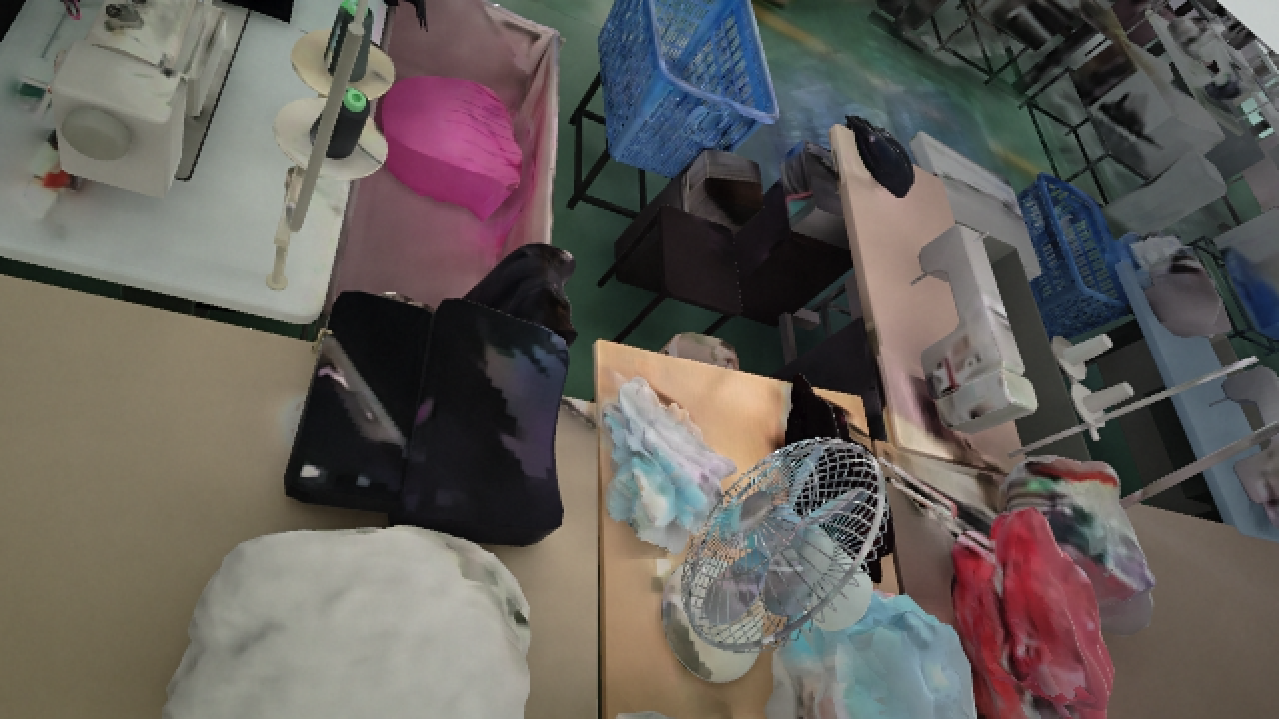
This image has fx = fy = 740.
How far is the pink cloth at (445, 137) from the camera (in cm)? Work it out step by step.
Physical size ≈ 34.5 cm
Edges: (382, 111), (521, 169)
Size in the image = √((521 − 382)² + (169 − 111)²) = 151 px
Depth = focal length × physical size / size in the image = 740 × 34.5 / 151 = 169.1 cm
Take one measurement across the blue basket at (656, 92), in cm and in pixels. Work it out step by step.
Physical size ≈ 55.6 cm
Edges: (601, 92), (771, 76)
Size in the image = √((771 − 601)² + (92 − 76)²) = 171 px
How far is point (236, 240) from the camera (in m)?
1.178
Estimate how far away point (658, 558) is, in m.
1.367
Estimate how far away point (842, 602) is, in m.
1.087
